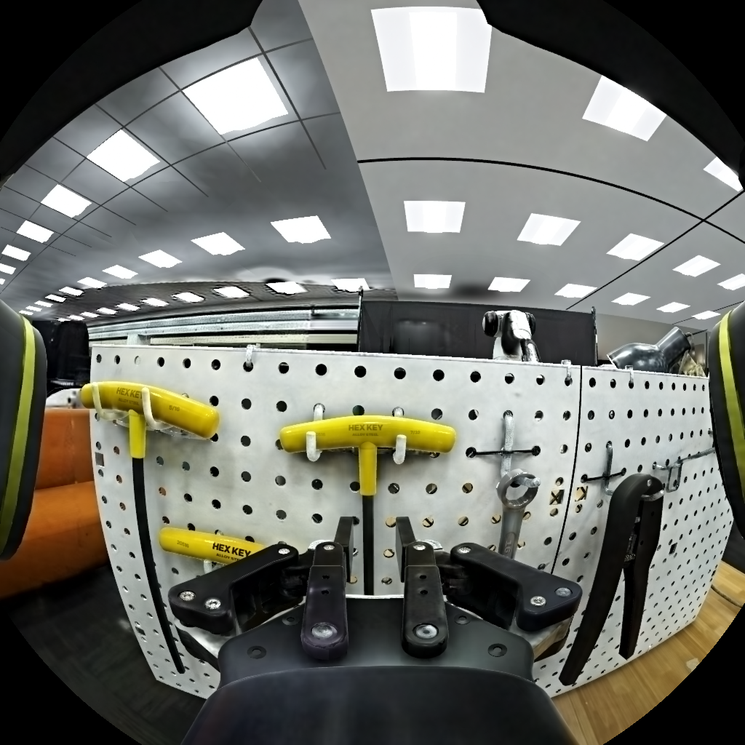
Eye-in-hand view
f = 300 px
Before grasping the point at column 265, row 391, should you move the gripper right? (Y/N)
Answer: N
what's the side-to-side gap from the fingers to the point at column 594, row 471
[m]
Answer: 0.18 meters right
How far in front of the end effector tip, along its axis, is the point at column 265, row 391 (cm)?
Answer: 3 centimeters
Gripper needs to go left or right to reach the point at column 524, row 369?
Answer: right
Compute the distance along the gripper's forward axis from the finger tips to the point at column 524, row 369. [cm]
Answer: 3 centimeters
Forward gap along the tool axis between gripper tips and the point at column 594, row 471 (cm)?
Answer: 3 centimeters
